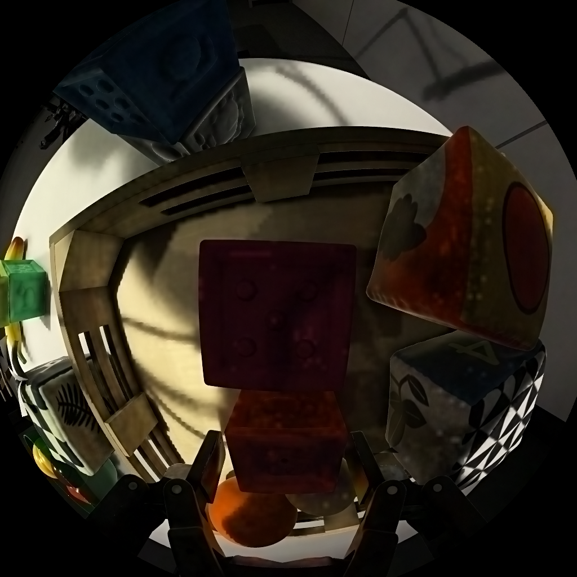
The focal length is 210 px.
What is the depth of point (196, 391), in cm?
12.7
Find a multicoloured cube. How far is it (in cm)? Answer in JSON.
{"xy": [496, 228], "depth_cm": 4.2}
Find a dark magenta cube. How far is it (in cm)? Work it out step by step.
Pixel: (302, 323)
Endpoints: (198, 313), (352, 319)
Size in the image = sqrt((352 - 198)^2 + (319 - 313)^2) = 154 px
True size: about 5.3 cm
Depth = focal length * true size / size in the image = 210 * 5.3 / 154 = 7.2 cm
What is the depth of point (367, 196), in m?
0.12
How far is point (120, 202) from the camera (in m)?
0.07
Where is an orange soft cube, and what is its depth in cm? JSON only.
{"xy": [262, 446], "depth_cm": 7.9}
